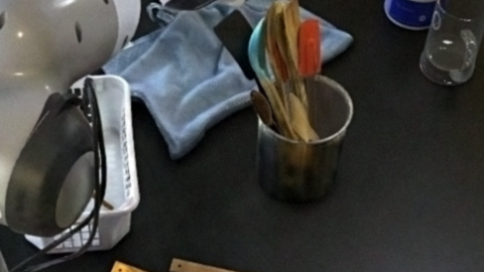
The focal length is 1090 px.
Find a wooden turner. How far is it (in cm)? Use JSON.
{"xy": [268, 22], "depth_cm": 159.8}
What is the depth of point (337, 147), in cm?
165.7
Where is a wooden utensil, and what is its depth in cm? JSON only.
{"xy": [278, 31], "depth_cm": 161.8}
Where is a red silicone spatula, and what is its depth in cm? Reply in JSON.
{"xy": [306, 44], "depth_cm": 166.2}
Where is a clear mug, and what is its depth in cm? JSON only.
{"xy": [452, 50], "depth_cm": 182.5}
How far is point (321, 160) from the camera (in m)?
1.652
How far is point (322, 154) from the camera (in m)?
1.641
